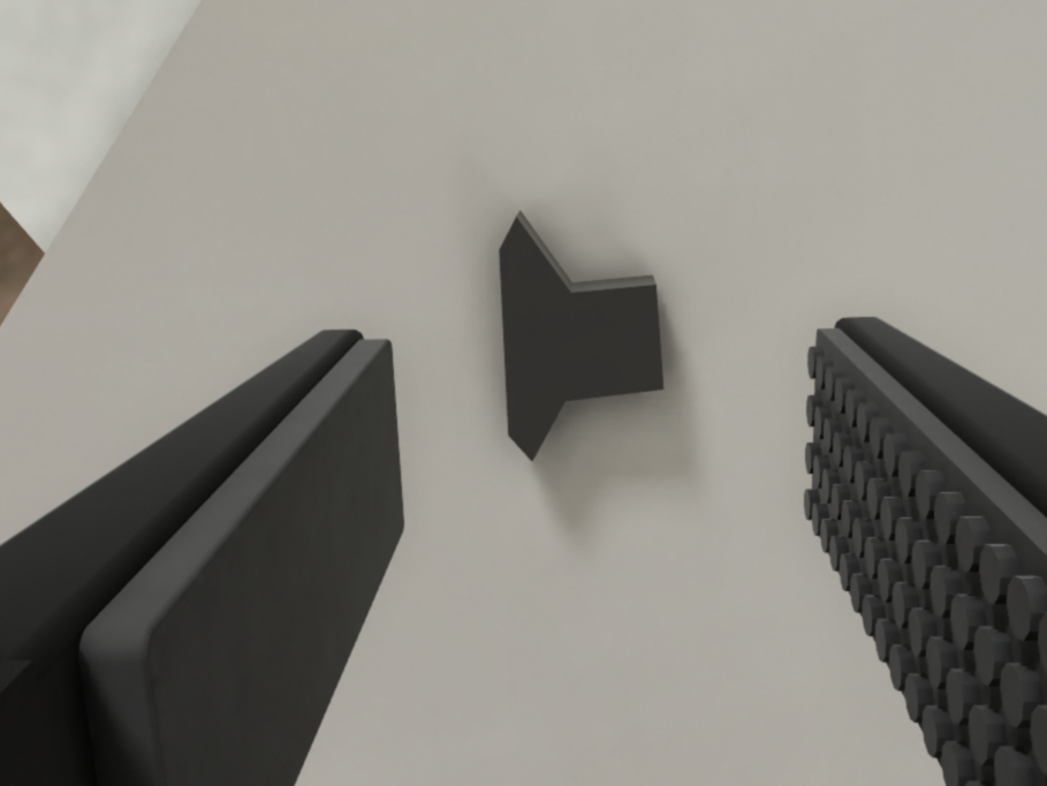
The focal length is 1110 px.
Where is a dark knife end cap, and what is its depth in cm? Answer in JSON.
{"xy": [562, 340], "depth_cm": 15.3}
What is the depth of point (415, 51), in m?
0.153
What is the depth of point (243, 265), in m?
0.161
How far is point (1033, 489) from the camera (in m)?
0.061
